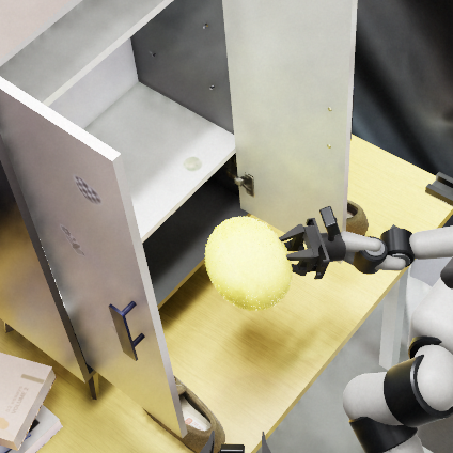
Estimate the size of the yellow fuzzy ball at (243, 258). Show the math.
True size ≈ 18.1 cm
Edges: (219, 224), (276, 303)
Apparent size = √((276 − 219)² + (303 − 224)²) = 97 px
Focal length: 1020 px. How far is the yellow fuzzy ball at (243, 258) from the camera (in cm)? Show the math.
Depth = focal length × true size ÷ apparent size = 1020 × 18.1 ÷ 97 = 190.3 cm
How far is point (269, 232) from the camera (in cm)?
188.6
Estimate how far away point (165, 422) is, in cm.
190.8
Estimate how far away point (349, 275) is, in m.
2.232
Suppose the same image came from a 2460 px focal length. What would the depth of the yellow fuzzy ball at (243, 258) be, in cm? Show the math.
Depth = focal length × true size ÷ apparent size = 2460 × 18.1 ÷ 97 = 459.0 cm
